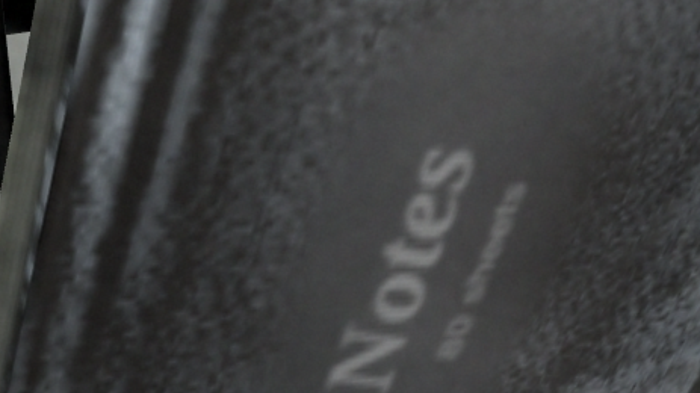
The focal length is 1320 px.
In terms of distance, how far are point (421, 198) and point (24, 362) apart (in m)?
0.035

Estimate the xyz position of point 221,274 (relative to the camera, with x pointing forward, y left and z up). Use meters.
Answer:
(0.111, 0.011, -0.006)

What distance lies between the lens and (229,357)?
0.117m

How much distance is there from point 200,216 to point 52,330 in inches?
0.58

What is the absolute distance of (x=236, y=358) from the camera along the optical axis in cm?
11.8

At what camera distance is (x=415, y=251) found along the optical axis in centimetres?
11.9

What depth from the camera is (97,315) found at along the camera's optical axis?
0.108 m

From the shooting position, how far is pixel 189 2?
95 mm

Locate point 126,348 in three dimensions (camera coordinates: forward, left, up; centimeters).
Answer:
(11.2, 1.8, -1.3)

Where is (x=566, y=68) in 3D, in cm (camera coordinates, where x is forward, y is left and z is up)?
(11.3, -1.9, 1.1)

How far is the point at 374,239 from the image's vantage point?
116 millimetres

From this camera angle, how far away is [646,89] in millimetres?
119

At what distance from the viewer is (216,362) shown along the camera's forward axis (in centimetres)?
11.7

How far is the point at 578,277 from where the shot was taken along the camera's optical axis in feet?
0.430

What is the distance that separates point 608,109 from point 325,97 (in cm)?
2.9
